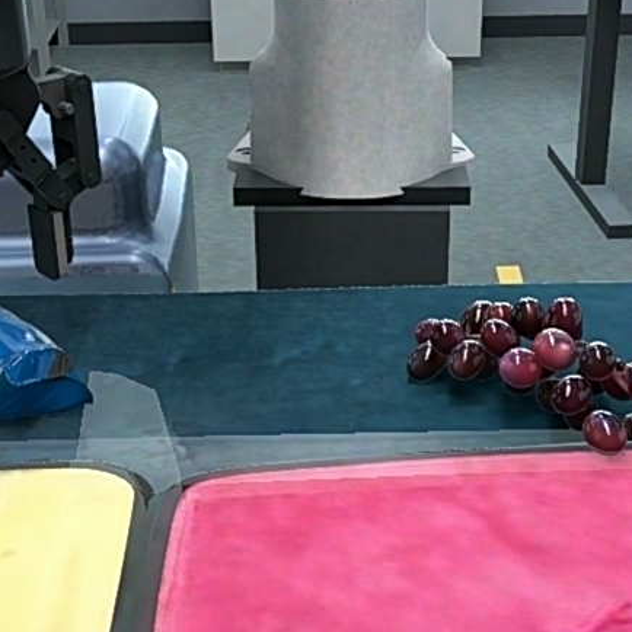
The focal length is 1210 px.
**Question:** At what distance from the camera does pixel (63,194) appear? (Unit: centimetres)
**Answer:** 61.5 cm

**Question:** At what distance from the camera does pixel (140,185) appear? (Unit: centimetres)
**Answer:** 92.7 cm

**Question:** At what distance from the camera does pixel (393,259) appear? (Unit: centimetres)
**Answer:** 87.8 cm

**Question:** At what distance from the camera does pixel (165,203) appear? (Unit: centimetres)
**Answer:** 100.7 cm

